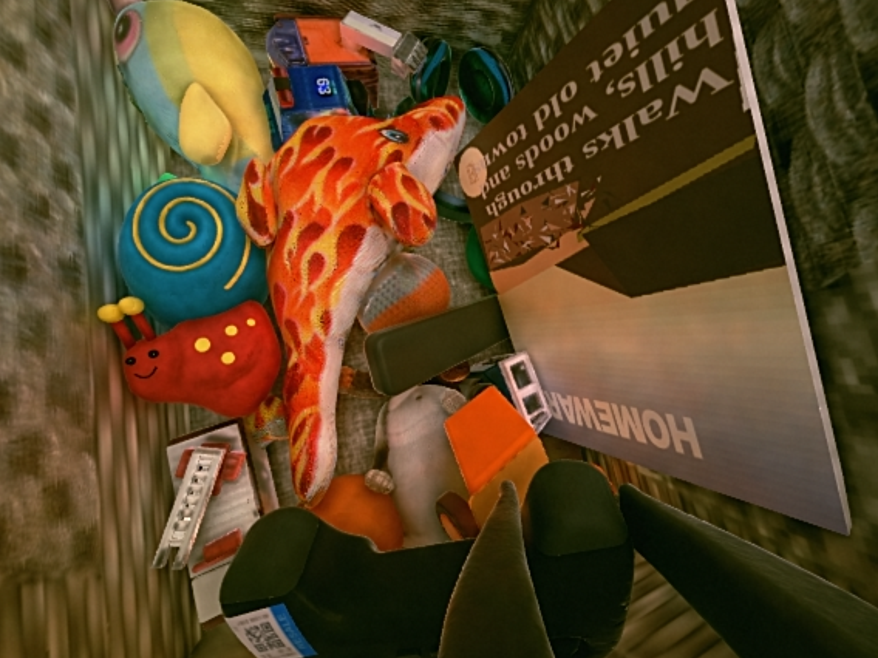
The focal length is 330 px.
the flame patterned plush toy at [311, 230] L/R of the jaws - left
axial distance tip to the flame patterned plush toy at [311, 230] - 64mm
the magazine at [682, 368] side relative to gripper (left/right) - right
